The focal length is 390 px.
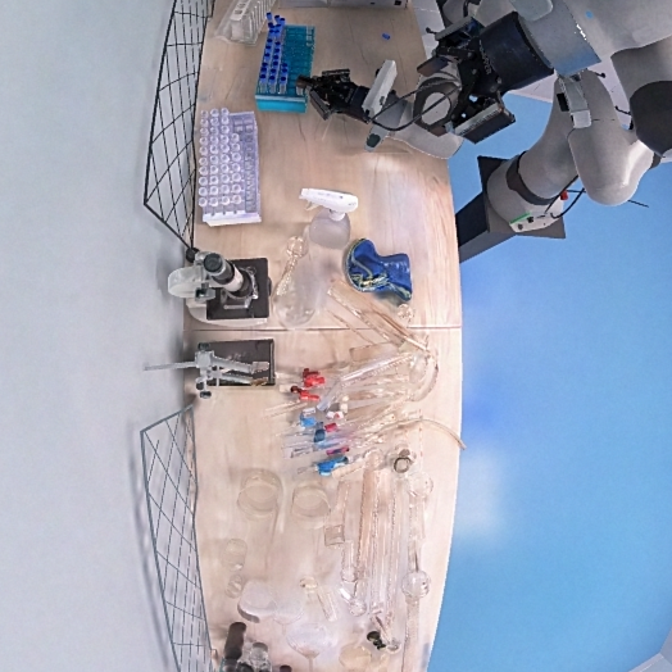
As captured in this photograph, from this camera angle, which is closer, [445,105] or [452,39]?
[452,39]

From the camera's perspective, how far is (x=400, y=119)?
660mm

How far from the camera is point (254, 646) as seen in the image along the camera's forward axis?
0.740 metres

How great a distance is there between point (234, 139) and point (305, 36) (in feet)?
1.314

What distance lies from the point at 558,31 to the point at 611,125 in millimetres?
345

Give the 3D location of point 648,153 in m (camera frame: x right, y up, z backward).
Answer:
(0.520, 0.281, -0.438)

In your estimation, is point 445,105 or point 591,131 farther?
point 445,105

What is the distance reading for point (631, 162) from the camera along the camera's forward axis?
446 mm

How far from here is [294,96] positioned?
0.730 metres

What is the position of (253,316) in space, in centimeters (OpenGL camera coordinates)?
(-14.8, 3.5, -68.0)

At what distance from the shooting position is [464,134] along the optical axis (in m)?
0.350

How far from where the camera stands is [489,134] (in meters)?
0.349

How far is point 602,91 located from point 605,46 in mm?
351

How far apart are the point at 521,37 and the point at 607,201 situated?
372mm

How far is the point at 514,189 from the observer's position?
724mm

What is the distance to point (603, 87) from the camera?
45.1cm

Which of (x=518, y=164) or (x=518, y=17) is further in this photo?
(x=518, y=164)
